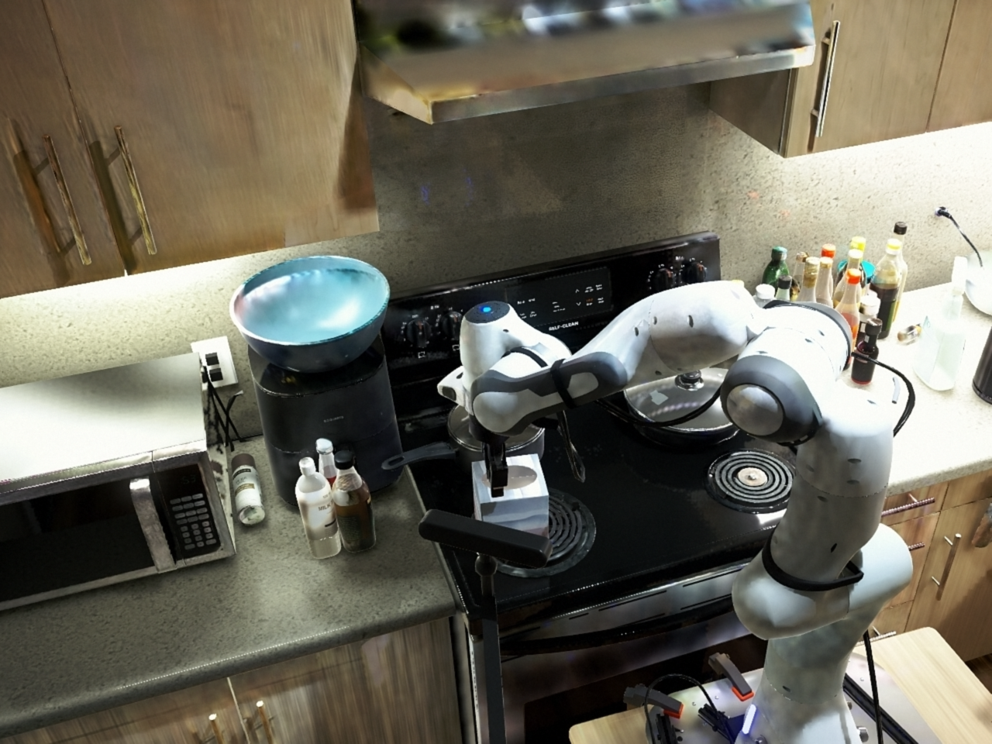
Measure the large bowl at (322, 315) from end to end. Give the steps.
Real span ≈ 28.8 cm
Edge pixels: (230, 314), (385, 314)
Span in pixels = 385 - 230 = 155 px
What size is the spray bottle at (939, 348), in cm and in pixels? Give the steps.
Real span ≈ 21.9 cm
Edge pixels: (930, 387), (953, 294)
Span in pixels = √((953 - 930)² + (387 - 294)²) = 96 px
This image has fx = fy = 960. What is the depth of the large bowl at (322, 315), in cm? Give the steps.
Depth = focal length · real span / span in pixels = 960 · 28.8 / 155 = 178.4 cm
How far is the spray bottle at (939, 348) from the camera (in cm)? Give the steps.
Depth = focal length · real span / span in pixels = 960 · 21.9 / 96 = 219.0 cm
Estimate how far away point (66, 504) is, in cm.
161.7
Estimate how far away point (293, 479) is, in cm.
186.2
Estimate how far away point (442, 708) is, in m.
1.905
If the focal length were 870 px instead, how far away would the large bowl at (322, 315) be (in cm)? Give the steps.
Depth = focal length · real span / span in pixels = 870 · 28.8 / 155 = 161.7 cm
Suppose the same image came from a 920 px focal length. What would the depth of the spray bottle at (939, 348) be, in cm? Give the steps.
Depth = focal length · real span / span in pixels = 920 · 21.9 / 96 = 209.9 cm
